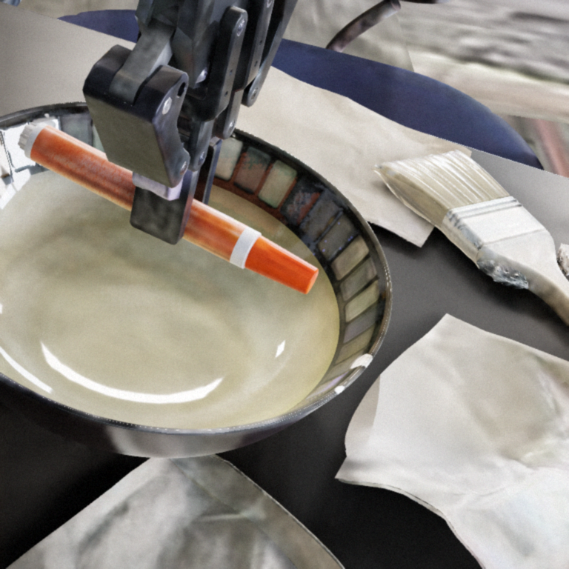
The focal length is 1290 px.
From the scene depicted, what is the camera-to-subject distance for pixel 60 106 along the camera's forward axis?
58.5 centimetres

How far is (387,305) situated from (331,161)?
0.19m

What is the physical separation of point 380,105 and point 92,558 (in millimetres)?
817

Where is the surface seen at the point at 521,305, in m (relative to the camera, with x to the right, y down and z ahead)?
(0.120, 0.011, 0.656)

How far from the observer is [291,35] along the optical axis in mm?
2253

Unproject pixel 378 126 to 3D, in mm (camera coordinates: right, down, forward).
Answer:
(54, -91, 745)

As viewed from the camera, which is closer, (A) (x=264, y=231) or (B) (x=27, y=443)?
(B) (x=27, y=443)

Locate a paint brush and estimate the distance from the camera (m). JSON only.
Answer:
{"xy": [435, 184], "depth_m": 0.692}

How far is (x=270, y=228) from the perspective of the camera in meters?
0.60

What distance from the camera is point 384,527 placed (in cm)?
52.6

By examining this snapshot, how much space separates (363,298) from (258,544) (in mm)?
117

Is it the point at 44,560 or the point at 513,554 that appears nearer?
the point at 44,560

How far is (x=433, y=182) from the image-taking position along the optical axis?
27.26 inches

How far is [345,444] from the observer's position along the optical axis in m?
0.54

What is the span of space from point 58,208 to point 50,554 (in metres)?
0.18

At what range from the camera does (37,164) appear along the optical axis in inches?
22.94

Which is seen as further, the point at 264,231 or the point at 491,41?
the point at 491,41

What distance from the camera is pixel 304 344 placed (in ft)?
1.84
